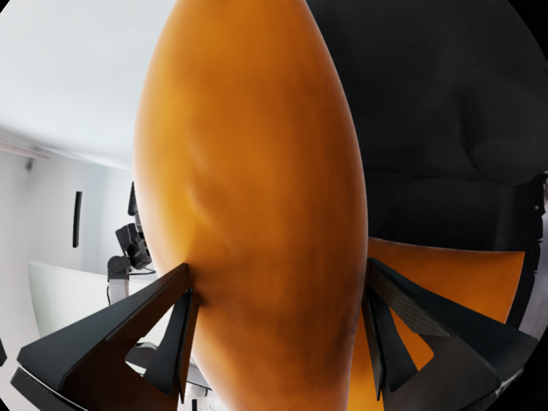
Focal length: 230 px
Query: Which one is more distant from the lens: pixel 420,262 or pixel 182,101? Reply in plain English.
Result: Pixel 420,262.
Query: Let me know the depth of pixel 273,133. Reply in plain English.
Result: Its depth is about 6.5 cm.
Query: Pixel 100,91 is how far from pixel 182,101? Reply in plain English.
Result: Looks like 87.4 cm.
Query: Is it pixel 100,91 or pixel 363,118 that's closer to the camera? Reply in plain English.
Result: Going with pixel 363,118.
Query: Work out which of pixel 411,259 and pixel 215,152 is closer to the camera. Reply in plain English.
Result: Pixel 215,152.
Query: What is the Euclidean distance between pixel 273,133 and pixel 215,152? Reply in plain English.
Result: The distance is about 2.1 cm.
Query: How far is pixel 420,262 located from pixel 363,118? Reply in plain English.
Result: 21.0 cm
